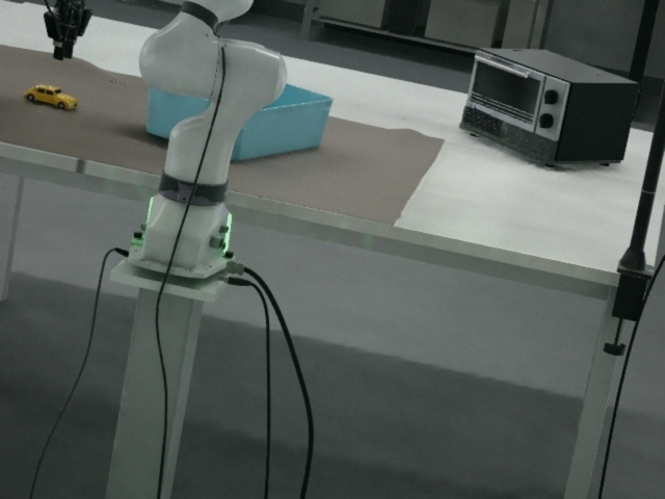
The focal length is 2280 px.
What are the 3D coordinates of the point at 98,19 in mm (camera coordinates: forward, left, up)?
(5527, 568, 558)

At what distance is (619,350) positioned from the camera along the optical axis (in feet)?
13.496

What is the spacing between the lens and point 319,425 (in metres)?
5.236

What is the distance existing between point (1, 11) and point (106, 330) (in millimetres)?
825

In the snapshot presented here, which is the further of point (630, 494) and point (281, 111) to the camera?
point (630, 494)

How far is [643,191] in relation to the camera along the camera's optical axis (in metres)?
4.049

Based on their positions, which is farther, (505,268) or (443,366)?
(443,366)

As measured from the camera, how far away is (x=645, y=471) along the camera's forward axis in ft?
17.494

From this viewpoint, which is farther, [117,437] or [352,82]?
[352,82]

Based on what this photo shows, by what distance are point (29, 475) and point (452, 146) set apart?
1125 mm

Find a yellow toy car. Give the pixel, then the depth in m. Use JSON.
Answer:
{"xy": [50, 97], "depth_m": 4.526}

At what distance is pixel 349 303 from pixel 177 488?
159.6cm

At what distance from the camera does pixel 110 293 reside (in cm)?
592.6

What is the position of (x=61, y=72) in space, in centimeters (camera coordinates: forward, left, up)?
(484.5, 57.6, 37.7)

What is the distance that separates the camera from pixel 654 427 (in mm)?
5656

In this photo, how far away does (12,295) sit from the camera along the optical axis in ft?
18.907

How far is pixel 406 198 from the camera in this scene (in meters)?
4.318

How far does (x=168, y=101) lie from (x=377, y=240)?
540 millimetres

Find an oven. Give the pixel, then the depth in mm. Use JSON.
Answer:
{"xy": [575, 112], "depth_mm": 4779}
